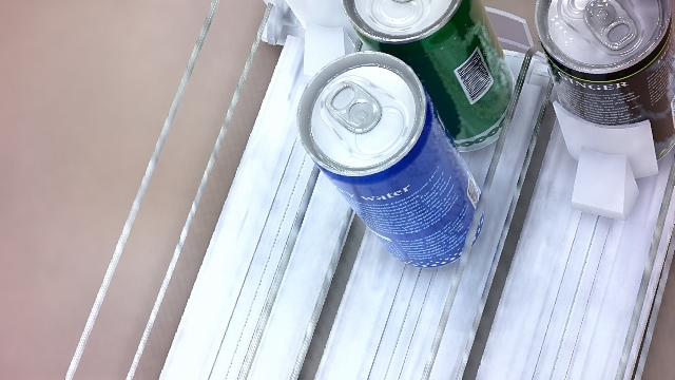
Depth to the blue water can at pixel (415, 182), please.
A) 0.050 m B) 0.109 m C) 0.239 m D) 0.522 m
D
Tell me if the spot at pixel (368, 113) is beyond 0.25 m from the camera.
A) Yes B) No
A
How far off is the spot at pixel (39, 60) from whoever took this picture?
A) 1.530 m B) 0.512 m C) 0.737 m D) 1.062 m
C
What's the camera depth reading for the spot at pixel (231, 270)?
A) 0.650 m B) 1.335 m
A
Please determine how far apart the spot at pixel (368, 113) and the spot at pixel (605, 230) are.
A) 0.316 m B) 0.151 m C) 0.218 m
B
Quick one: depth of the spot at pixel (46, 68)?
A) 0.734 m B) 0.404 m C) 1.336 m D) 0.222 m
A
If I'm looking through this camera, how far away is the spot at pixel (572, 57)?
A) 0.515 m B) 0.256 m
A
